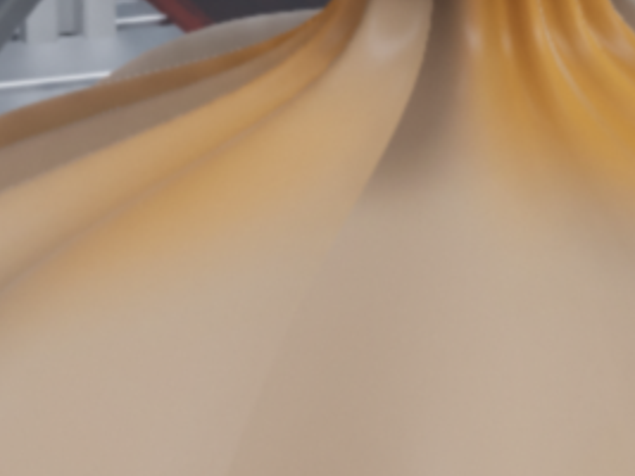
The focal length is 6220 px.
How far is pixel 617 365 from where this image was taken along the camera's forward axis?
0.515 metres

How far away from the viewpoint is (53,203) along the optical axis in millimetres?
543

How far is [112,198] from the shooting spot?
542 millimetres

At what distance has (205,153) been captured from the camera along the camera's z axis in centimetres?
54.4

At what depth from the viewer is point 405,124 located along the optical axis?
0.540 metres

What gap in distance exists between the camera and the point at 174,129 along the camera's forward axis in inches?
21.56

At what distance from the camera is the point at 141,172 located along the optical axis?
21.43 inches

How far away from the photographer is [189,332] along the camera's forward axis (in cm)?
52.1
